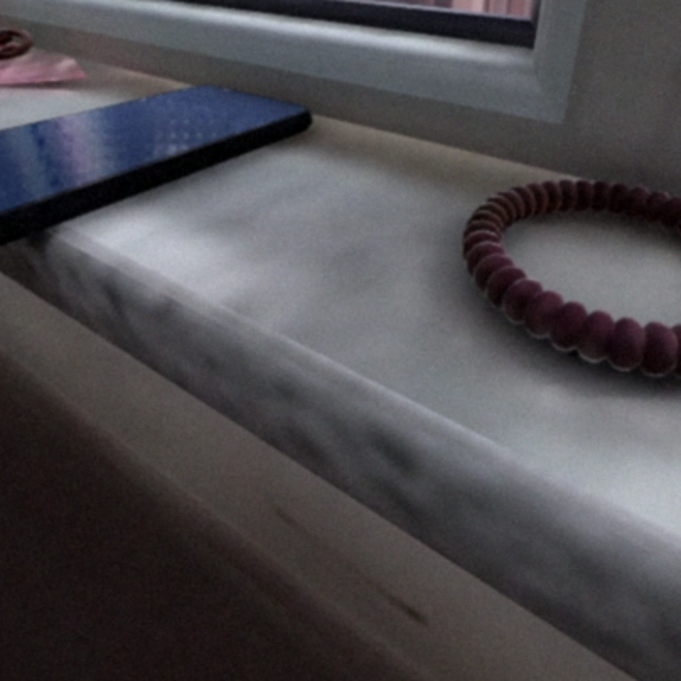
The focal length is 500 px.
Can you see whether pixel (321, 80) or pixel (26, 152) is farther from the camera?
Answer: pixel (321, 80)
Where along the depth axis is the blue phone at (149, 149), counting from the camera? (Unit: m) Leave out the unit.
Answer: 0.178
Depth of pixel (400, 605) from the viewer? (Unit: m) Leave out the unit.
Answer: 0.204
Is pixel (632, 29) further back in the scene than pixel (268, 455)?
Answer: No.
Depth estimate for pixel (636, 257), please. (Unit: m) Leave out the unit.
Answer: 0.130
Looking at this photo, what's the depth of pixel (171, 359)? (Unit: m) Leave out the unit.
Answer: 0.140
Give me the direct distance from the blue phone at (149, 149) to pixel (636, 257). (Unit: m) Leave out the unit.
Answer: 0.164
